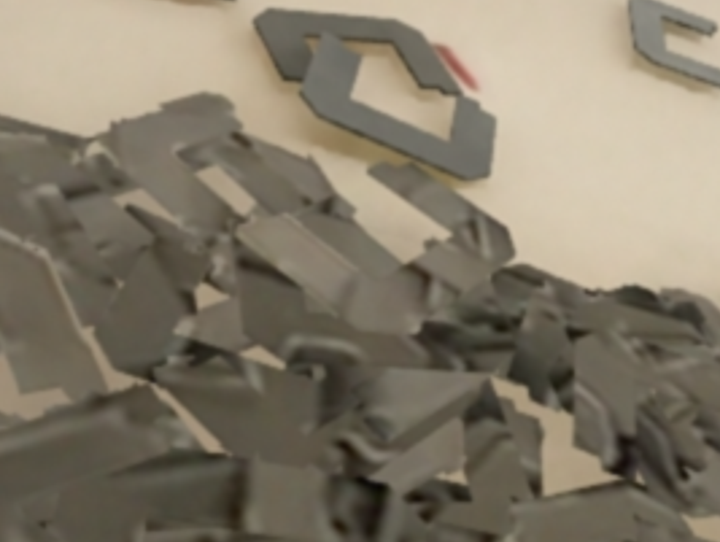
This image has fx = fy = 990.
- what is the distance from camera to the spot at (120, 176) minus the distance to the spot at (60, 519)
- 39 mm.
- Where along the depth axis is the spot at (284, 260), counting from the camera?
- 91 mm.
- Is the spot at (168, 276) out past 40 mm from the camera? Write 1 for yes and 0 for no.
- 1
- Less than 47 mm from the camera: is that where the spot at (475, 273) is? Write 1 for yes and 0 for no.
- 0
